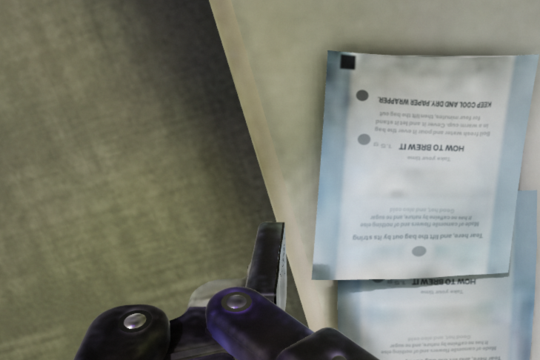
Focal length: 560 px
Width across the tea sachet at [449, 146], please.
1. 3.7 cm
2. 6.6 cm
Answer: 2
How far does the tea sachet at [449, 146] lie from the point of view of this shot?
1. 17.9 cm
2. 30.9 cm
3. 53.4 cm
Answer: 1
